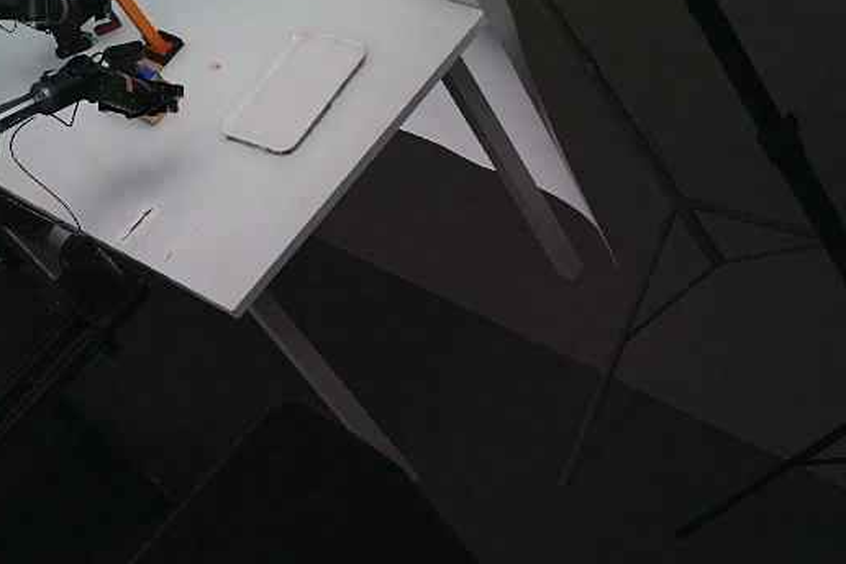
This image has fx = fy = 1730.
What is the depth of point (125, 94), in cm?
288.3
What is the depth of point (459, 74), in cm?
312.9
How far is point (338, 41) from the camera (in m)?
3.142
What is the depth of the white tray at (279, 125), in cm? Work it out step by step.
Real span ≈ 25.5 cm
Edges: (252, 142), (334, 36)
Apparent span = √((334 - 252)² + (142 - 36)²) = 134 px
Depth = focal length × real span / apparent span = 1730 × 25.5 / 134 = 329.2 cm
